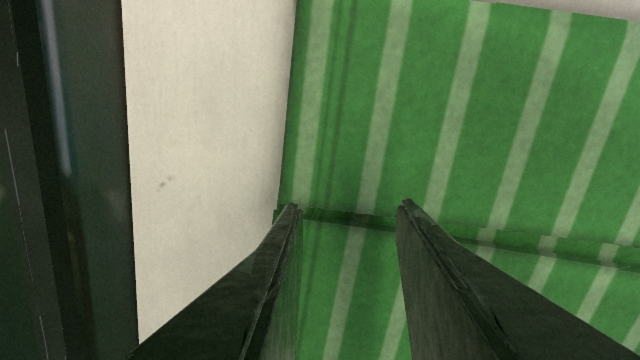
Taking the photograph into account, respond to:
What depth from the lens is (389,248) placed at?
0.189 m

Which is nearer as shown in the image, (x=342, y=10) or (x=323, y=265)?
(x=342, y=10)

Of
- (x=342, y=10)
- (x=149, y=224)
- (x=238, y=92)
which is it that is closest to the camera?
(x=342, y=10)

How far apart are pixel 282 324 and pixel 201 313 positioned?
0.019 metres

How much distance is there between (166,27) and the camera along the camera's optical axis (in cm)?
16.6

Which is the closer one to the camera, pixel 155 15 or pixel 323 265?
pixel 155 15

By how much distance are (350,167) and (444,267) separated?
91mm

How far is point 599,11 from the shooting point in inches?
6.24

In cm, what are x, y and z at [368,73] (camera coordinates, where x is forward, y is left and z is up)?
(16.1, -1.7, 3.7)

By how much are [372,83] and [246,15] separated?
0.050 meters

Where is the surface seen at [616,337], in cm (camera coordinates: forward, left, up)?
(20.4, -13.1, -6.9)

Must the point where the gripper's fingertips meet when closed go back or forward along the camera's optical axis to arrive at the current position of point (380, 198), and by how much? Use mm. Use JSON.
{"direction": "forward", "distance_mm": 52}

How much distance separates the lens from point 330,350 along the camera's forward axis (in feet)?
0.700

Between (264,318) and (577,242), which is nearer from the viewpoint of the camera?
(264,318)

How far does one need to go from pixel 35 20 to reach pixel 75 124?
0.042 m

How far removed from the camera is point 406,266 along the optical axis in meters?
0.114

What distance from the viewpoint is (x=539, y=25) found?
0.501ft

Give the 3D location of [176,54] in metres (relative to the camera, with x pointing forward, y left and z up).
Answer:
(0.170, 0.053, 0.046)

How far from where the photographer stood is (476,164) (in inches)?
6.81

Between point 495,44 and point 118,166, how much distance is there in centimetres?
15.9

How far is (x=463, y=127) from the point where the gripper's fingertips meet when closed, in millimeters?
70

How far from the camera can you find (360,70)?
0.160 metres

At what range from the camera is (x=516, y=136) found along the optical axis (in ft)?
0.551

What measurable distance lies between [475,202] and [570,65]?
58 mm

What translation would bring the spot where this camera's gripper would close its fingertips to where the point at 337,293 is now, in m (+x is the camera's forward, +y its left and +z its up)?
(0.072, 0.001, -0.029)

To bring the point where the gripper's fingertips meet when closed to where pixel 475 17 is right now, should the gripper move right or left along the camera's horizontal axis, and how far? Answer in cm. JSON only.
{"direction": "right", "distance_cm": 4.3}

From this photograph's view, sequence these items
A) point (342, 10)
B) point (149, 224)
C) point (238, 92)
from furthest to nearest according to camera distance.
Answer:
point (149, 224), point (238, 92), point (342, 10)
